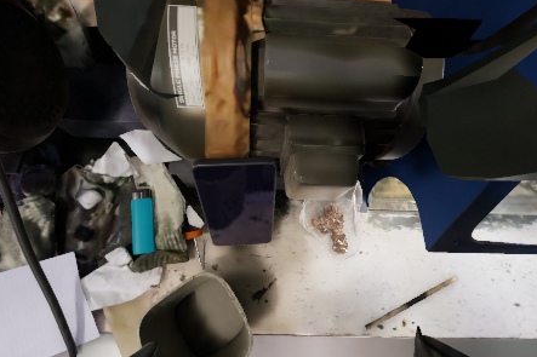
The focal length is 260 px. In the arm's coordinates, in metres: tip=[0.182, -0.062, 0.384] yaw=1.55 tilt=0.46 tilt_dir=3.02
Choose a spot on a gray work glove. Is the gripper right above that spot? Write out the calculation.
Gray work glove: at (165, 229)
Where the gripper would land: (262, 282)
Gap right in the picture ≈ -0.127 m
Gap up in the picture ≈ 0.066 m
Picture right, in the arm's axes = (cos(yaw), sin(yaw)) = (cos(1.55), sin(1.55)) = (0.021, 1.000)
Picture up, in the arm's axes = (-sin(yaw), cos(yaw)) = (-1.000, 0.021)
Move = gap right · picture right + gap up · picture up = -0.127 · (0.021, 1.000) + 0.066 · (-1.000, 0.021) = (-0.069, -0.126) m
Goal = tip + move = (0.182, -0.062) + (-0.069, -0.126) = (0.113, -0.188) m
Distance to move = √((-0.069)² + (-0.126)²) = 0.144 m
Lined up (within 0.02 m)? 0.144 ≥ 0.02, so no
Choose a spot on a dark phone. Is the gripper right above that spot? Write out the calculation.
Dark phone: at (241, 196)
Where the gripper would land: (262, 282)
Gap right in the picture ≈ -0.026 m
Gap up in the picture ≈ 0.092 m
Picture right, in the arm's axes = (cos(yaw), sin(yaw)) = (cos(1.55), sin(1.55)) = (0.021, 1.000)
Picture up, in the arm's axes = (-sin(yaw), cos(yaw)) = (-1.000, 0.021)
Move = gap right · picture right + gap up · picture up = -0.026 · (0.021, 1.000) + 0.092 · (-1.000, 0.021) = (-0.093, -0.024) m
Goal = tip + move = (0.182, -0.062) + (-0.093, -0.024) = (0.089, -0.086) m
Distance to move = √((-0.093)² + (-0.024)²) = 0.096 m
Lined up (within 0.02 m)? 0.096 ≥ 0.02, so no
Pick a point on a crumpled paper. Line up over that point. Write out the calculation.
Crumpled paper: at (108, 168)
Where the gripper would land: (262, 282)
Gap right in the picture ≈ -0.211 m
Gap up in the picture ≈ 0.145 m
Picture right, in the arm's axes = (cos(yaw), sin(yaw)) = (cos(1.55), sin(1.55)) = (0.021, 1.000)
Picture up, in the arm's axes = (-sin(yaw), cos(yaw)) = (-1.000, 0.021)
Move = gap right · picture right + gap up · picture up = -0.211 · (0.021, 1.000) + 0.145 · (-1.000, 0.021) = (-0.149, -0.208) m
Goal = tip + move = (0.182, -0.062) + (-0.149, -0.208) = (0.033, -0.270) m
Distance to move = √((-0.149)² + (-0.208)²) = 0.256 m
Lined up before the move (within 0.02 m)? 0.256 ≥ 0.02, so no
